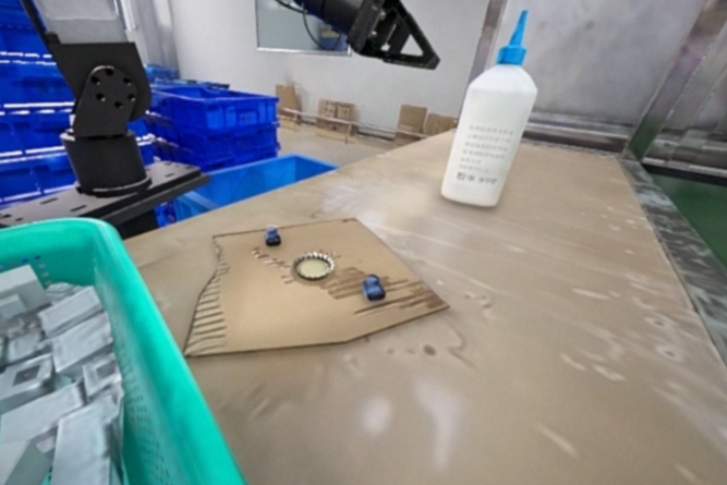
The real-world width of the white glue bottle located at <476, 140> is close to 7.1 cm.
